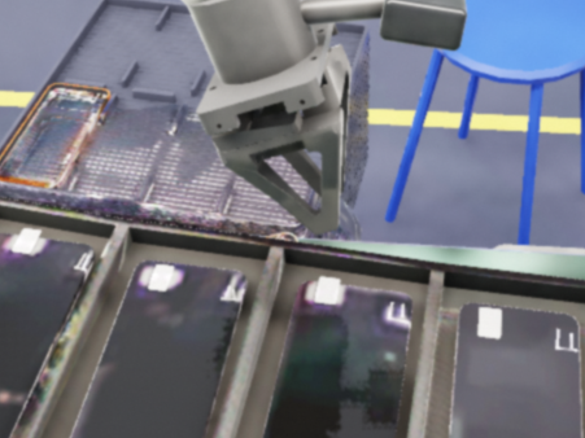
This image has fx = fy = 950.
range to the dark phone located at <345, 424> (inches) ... 21
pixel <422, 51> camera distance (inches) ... 91
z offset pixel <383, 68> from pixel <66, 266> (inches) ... 65
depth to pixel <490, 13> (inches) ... 64
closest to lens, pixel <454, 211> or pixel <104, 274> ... pixel <104, 274>
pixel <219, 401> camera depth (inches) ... 22
